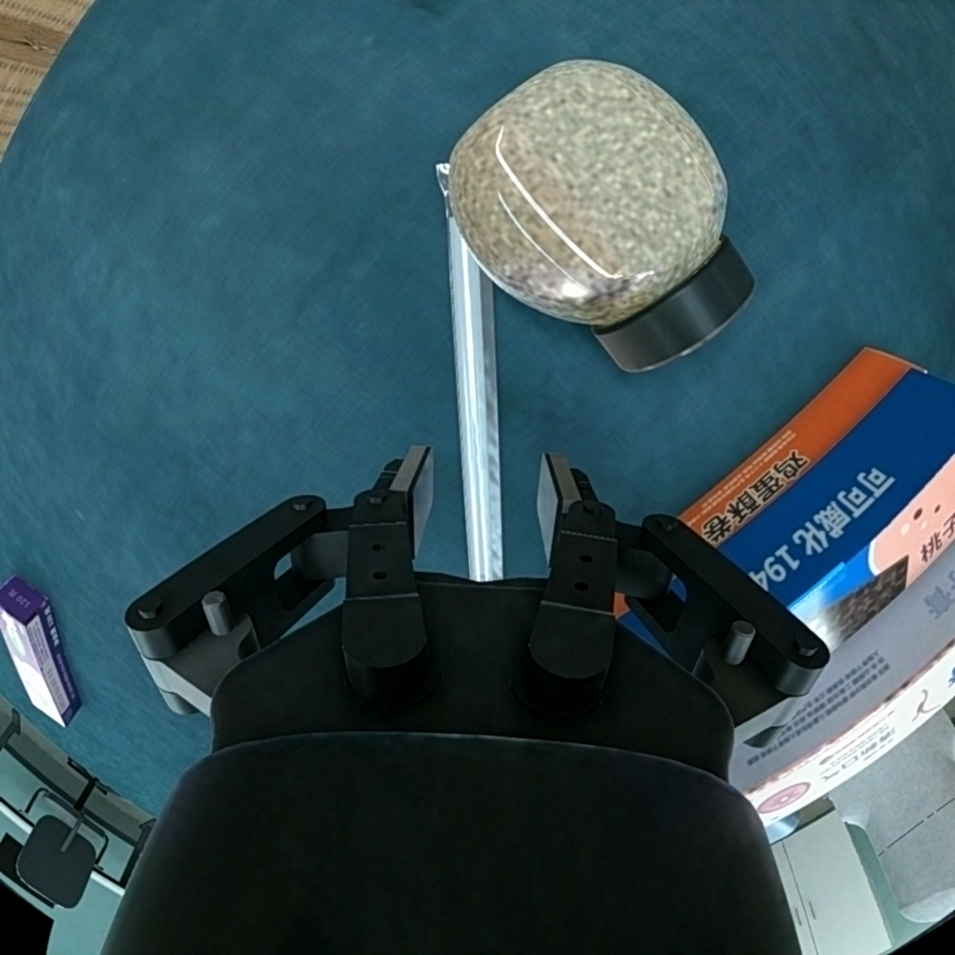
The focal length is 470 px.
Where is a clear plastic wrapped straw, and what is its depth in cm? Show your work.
Position in the image: (484, 451)
Endpoints: (456, 373), (495, 370)
Size in the image = sqrt((495 - 456)**2 + (373 - 370)**2) = 39 px
True size ~ 1.8 cm
Depth = focal length * true size / size in the image = 470 * 1.8 / 39 = 21.7 cm
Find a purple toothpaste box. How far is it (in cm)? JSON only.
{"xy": [24, 615], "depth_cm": 26.7}
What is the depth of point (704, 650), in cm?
8.0
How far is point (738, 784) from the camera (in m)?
0.140
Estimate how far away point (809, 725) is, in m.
0.135
